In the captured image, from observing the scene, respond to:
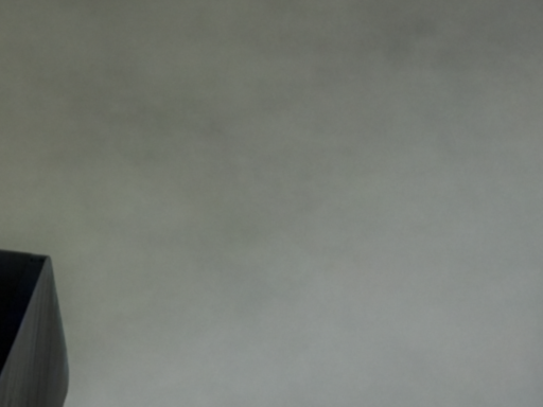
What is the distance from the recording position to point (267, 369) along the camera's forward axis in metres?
0.201

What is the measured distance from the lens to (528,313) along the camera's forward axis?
0.193m

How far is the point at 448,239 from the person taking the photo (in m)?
0.184

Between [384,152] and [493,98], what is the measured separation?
19 mm

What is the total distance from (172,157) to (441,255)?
49 millimetres

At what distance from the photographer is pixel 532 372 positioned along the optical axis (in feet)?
0.656

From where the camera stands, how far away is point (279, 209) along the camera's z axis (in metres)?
0.182

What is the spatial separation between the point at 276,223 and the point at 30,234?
42mm

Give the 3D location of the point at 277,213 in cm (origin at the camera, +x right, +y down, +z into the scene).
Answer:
(0.1, 0.2, 18.3)

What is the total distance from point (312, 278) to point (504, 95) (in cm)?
4.6

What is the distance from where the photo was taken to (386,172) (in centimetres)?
17.8

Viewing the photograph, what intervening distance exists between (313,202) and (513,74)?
3.9 cm

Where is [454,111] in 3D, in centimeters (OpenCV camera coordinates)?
(2.9, -1.4, 17.1)

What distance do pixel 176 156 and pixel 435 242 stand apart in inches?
1.80

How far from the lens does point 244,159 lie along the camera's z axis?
17.7cm

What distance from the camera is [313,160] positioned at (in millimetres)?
177

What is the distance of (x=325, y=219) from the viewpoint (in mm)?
183

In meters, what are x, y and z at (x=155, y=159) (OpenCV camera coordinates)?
(-0.019, -0.007, 0.178)
